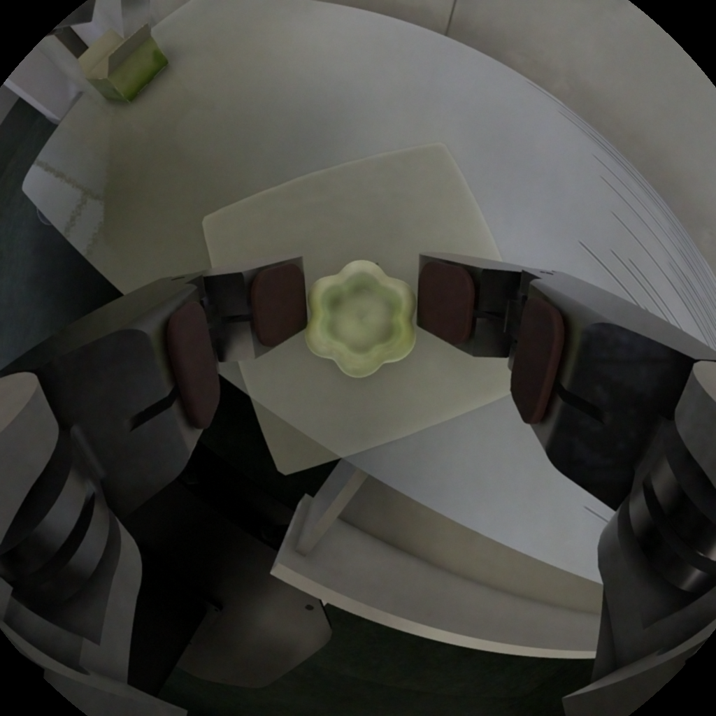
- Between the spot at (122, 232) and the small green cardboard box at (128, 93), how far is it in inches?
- 6.3 in
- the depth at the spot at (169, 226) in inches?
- 6.4 in
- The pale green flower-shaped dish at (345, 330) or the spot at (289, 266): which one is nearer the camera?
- The spot at (289, 266)
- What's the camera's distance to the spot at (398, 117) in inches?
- 6.4 in
